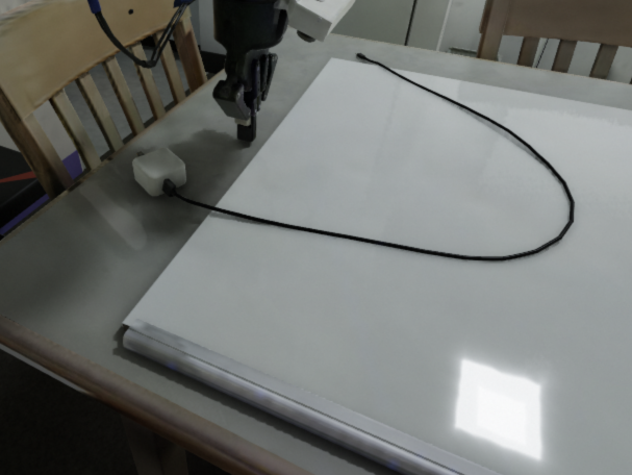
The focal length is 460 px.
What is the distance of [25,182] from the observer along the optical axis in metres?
0.96

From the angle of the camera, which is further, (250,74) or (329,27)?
(250,74)

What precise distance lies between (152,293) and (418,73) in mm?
568

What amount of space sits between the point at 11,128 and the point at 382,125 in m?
0.45

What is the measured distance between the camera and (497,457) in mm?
320

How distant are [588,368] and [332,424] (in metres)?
0.20

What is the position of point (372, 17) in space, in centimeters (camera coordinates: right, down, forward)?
(24.2, -97.7, 199.0)

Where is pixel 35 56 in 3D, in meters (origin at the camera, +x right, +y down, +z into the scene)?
(-0.332, -0.214, 0.482)

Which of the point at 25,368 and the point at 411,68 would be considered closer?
the point at 411,68

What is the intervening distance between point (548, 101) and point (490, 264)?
38.4 cm

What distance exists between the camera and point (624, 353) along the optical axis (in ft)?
1.29

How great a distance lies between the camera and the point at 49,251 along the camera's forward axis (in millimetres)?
397

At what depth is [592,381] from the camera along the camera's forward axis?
0.37 meters

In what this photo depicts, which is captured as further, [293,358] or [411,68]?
[411,68]

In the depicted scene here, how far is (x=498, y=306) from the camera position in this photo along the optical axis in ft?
1.35

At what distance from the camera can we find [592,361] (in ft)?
1.26

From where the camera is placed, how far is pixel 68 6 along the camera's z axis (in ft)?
1.73
